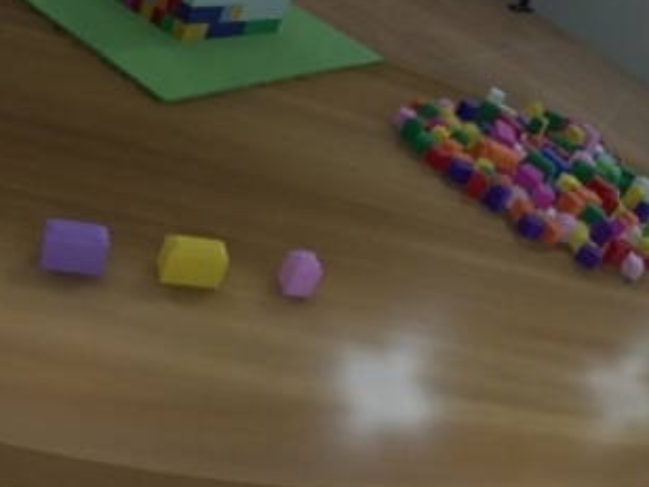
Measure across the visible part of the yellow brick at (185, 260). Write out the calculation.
True size ≈ 1.8 cm
Edge pixels: (158, 257), (227, 265)
Apparent size = √((227 − 158)² + (265 − 257)²) = 69 px
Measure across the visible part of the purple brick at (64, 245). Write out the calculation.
True size ≈ 1.6 cm
Edge pixels: (42, 243), (107, 251)
Apparent size = √((107 − 42)² + (251 − 243)²) = 65 px
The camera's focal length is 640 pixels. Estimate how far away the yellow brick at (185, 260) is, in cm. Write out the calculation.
Depth = focal length × true size / apparent size = 640 × 1.8 / 69 = 16.7 cm
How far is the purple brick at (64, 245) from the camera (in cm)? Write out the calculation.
Depth = focal length × true size / apparent size = 640 × 1.6 / 65 = 15.8 cm
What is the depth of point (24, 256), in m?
0.158
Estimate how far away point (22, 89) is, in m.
0.221
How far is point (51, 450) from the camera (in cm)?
11.9
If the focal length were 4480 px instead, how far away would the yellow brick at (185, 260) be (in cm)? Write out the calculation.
Depth = focal length × true size / apparent size = 4480 × 1.8 / 69 = 116.9 cm
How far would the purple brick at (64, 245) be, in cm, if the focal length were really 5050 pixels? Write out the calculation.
Depth = focal length × true size / apparent size = 5050 × 1.6 / 65 = 124.3 cm
